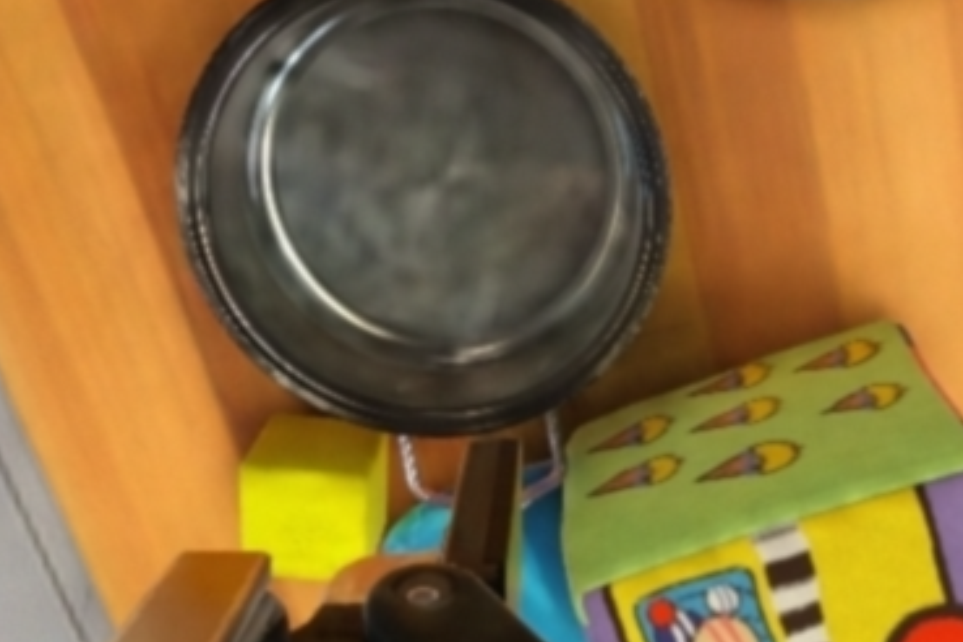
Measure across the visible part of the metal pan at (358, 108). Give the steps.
True size: about 10.1 cm
Edge pixels: (248, 10), (608, 370)
Size in the image = sqrt((608 - 248)^2 + (370 - 10)^2) = 509 px
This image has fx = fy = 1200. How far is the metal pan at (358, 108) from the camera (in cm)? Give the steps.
Distance = focal length * true size / size in the image = 1200 * 10.1 / 509 = 23.8 cm
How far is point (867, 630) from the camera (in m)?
0.21
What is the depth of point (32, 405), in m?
0.30
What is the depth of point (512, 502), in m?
0.14
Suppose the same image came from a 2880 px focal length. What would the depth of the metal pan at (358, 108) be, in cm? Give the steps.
Distance = focal length * true size / size in the image = 2880 * 10.1 / 509 = 57.1 cm
